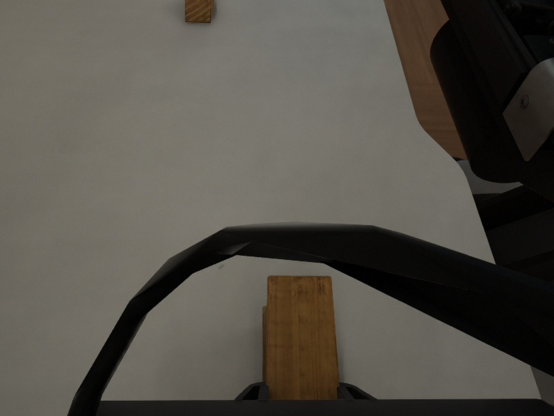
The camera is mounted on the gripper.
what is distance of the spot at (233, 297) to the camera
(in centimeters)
Somewhere near 24.7 cm.

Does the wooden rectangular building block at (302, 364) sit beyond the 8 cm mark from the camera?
Yes

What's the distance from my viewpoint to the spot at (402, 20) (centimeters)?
It's 173.9 cm away.

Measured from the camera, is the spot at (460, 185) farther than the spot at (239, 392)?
Yes

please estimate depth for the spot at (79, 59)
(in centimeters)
Roughly 36.3 cm.

